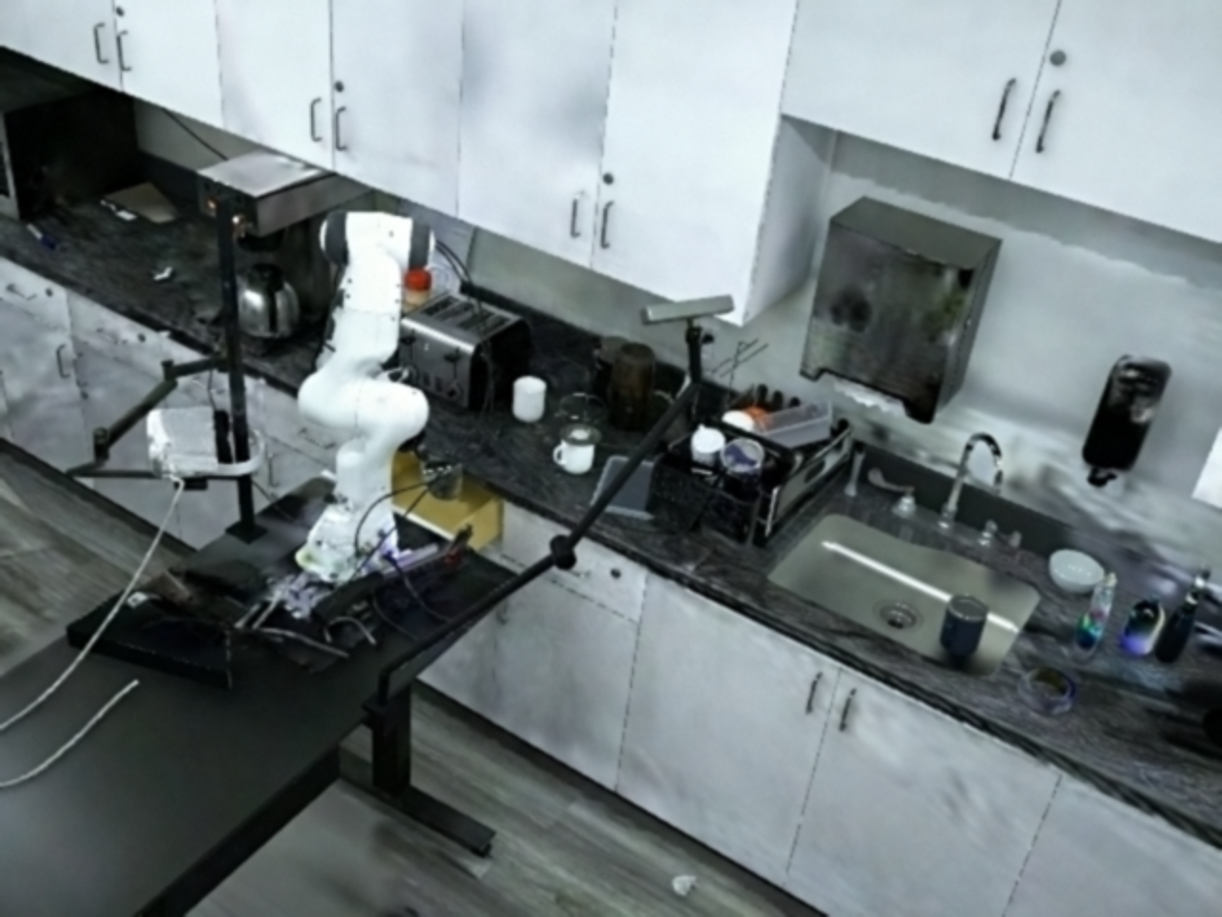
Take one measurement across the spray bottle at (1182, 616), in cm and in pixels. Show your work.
Physical span ≈ 23.2 cm
Edge pixels: (1162, 662), (1207, 563)
Span in the image = sqrt((1207 - 1162)^2 + (662 - 563)^2) = 109 px
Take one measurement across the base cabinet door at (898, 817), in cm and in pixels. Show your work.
Physical span ≈ 47.2 cm
Edge pixels: (811, 781), (1022, 869)
Span in the image = sqrt((1022 - 811)^2 + (869 - 781)^2) = 229 px
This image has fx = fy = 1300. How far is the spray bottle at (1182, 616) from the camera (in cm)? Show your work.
Distance from the camera = focal length * physical span / span in the image = 1300 * 23.2 / 109 = 276.7 cm
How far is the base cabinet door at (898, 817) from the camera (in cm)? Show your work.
Distance from the camera = focal length * physical span / span in the image = 1300 * 47.2 / 229 = 267.9 cm
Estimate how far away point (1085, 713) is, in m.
2.56
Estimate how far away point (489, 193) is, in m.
3.06
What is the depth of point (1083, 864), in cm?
255.7
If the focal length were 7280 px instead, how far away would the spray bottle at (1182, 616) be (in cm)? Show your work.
Distance from the camera = focal length * physical span / span in the image = 7280 * 23.2 / 109 = 1549.5 cm
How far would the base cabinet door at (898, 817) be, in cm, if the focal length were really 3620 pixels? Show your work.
Distance from the camera = focal length * physical span / span in the image = 3620 * 47.2 / 229 = 746.1 cm
